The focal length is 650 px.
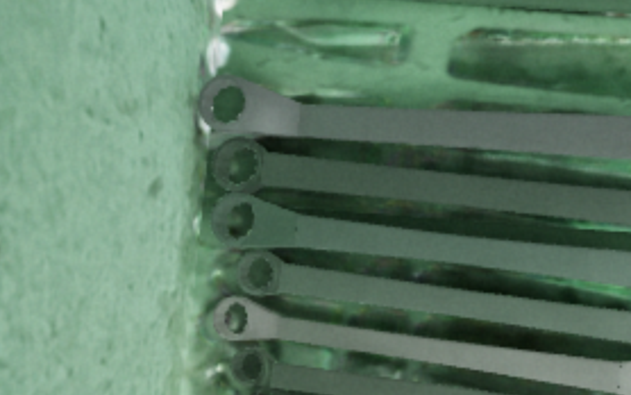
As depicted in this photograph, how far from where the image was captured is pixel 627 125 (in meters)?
0.289

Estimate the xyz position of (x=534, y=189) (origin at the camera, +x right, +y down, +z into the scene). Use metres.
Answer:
(0.110, -0.004, 0.314)

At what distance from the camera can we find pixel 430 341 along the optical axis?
1.063 ft

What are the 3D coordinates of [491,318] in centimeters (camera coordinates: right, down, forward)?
(8.8, 6.1, 31.1)

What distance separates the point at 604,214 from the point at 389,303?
4.62 inches

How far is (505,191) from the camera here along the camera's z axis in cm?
31.9

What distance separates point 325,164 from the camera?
0.355 metres

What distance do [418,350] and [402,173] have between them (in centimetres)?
9.2

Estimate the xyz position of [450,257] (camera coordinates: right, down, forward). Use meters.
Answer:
(0.068, 0.030, 0.320)

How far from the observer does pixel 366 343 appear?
33.9cm

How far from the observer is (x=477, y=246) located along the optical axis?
1.038 ft

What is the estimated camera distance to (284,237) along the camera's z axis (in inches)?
13.82

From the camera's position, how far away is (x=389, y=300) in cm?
33.0

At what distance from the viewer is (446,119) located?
0.334 metres
